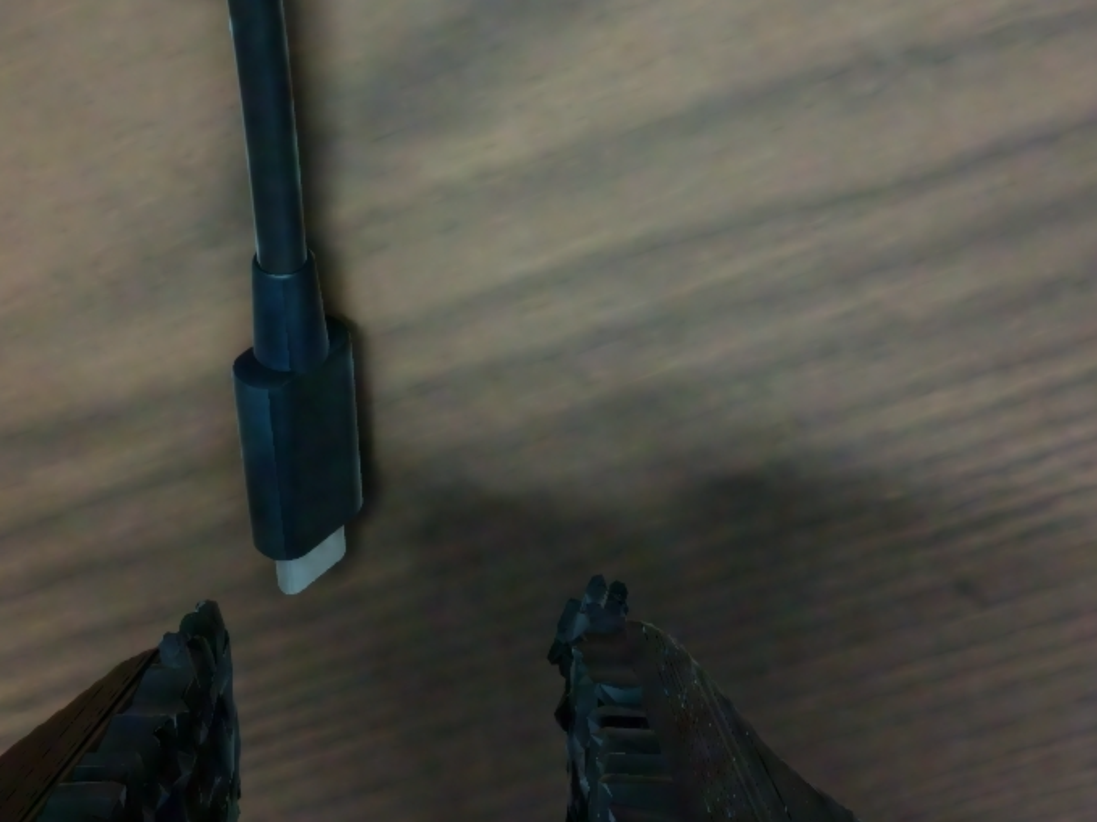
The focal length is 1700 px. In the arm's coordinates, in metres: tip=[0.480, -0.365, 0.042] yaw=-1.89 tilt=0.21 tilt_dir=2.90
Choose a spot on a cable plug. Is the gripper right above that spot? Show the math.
Cable plug: at (288, 485)
Where the gripper would land: (413, 331)
Gap right in the picture: about -0.012 m
Gap up in the picture: about -0.008 m
Picture right, in the arm's axes = (cos(yaw), sin(yaw)) = (cos(-1.89), sin(-1.89)) = (-0.314, -0.949)
Picture up, in the arm's axes = (-sin(yaw), cos(yaw)) = (0.949, -0.314)
Move = gap right * picture right + gap up * picture up = -0.012 * (-0.314, -0.949) + (-0.008) * (0.949, -0.314) = (-0.004, 0.014) m
Goal = tip + move = (0.480, -0.365) + (-0.004, 0.014) = (0.476, -0.351) m
Length of the move = sqrt((-0.004)^2 + 0.014^2) = 0.015 m
Lined up (within 0.02 m)? 0.015 < 0.02, so yes
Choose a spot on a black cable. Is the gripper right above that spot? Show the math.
Black cable: at (277, 226)
Where the gripper would land: (413, 331)
Gap right in the picture: about -0.010 m
Gap up in the picture: about 0.019 m
Picture right, in the arm's axes = (cos(yaw), sin(yaw)) = (cos(-1.89), sin(-1.89)) = (-0.314, -0.949)
Picture up, in the arm's axes = (-sin(yaw), cos(yaw)) = (0.949, -0.314)
Move = gap right * picture right + gap up * picture up = -0.010 * (-0.314, -0.949) + 0.019 * (0.949, -0.314) = (0.021, 0.004) m
Goal = tip + move = (0.480, -0.365) + (0.021, 0.004) = (0.501, -0.361) m
Length of the move = sqrt(0.021^2 + 0.004^2) = 0.021 m
Lined up (within 0.02 m)? 0.021 >= 0.02, so no
